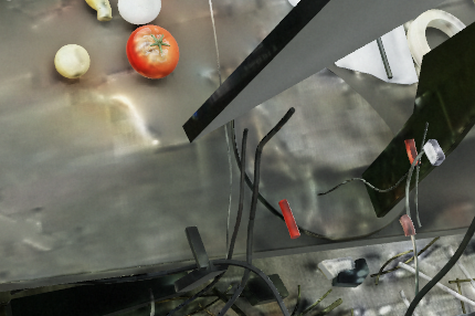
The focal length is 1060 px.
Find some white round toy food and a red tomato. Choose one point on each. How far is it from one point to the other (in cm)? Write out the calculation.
White round toy food: at (136, 10), depth ≈ 119.5 cm
Red tomato: at (147, 55), depth ≈ 116.6 cm
Difference in the image plane ≈ 5.4 cm
Depth difference = 119.5 - 116.6 = 2.9 cm
Distance = sqrt(difference in the image plane^2 + depth difference^2) = sqrt(5.4^2 + 2.9^2) = 6.1 cm
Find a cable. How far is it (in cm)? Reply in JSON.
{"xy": [471, 229], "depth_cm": 90.6}
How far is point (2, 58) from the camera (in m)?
1.116
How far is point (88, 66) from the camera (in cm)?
114.2
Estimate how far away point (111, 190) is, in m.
1.105
